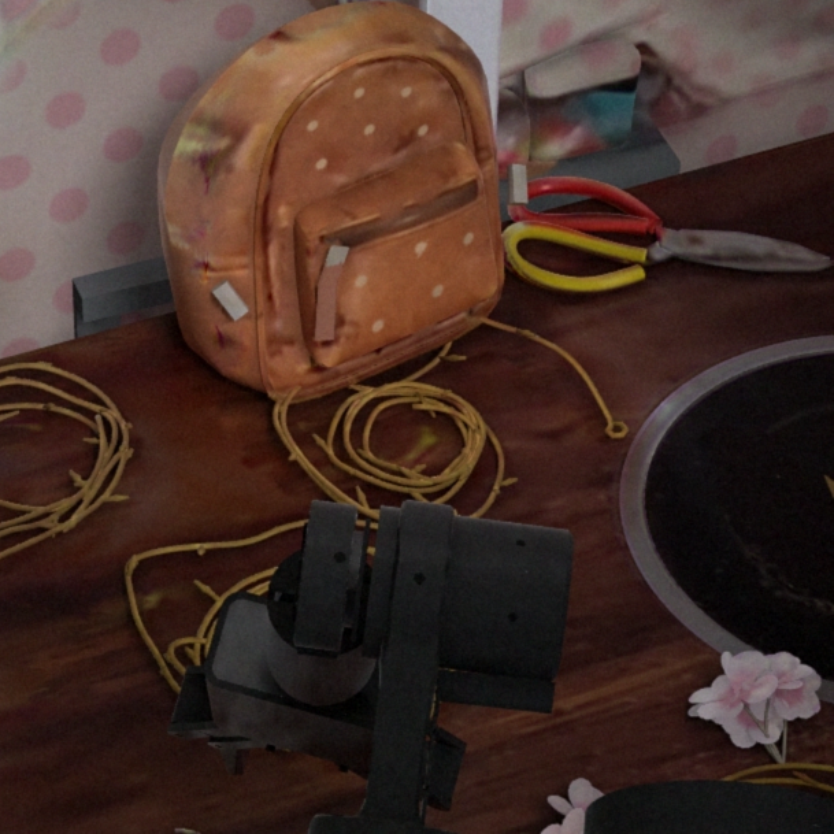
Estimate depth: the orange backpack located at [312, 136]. 1.91 m
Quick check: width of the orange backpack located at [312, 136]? 0.21 m
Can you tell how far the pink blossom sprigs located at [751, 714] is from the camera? 1.75 m
